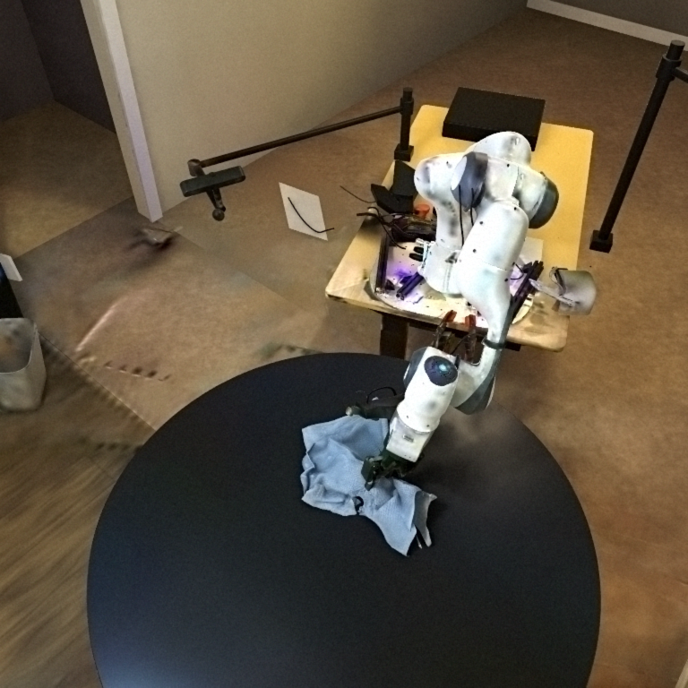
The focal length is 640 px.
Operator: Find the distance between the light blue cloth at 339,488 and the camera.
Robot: roughly 1.42 m
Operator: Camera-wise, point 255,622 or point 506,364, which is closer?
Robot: point 255,622
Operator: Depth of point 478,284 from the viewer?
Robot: roughly 1.21 m
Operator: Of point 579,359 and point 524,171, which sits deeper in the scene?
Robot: point 579,359
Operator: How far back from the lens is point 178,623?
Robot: roughly 1.25 m
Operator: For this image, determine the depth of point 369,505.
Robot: roughly 1.40 m
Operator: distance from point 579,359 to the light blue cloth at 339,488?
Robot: roughly 1.66 m
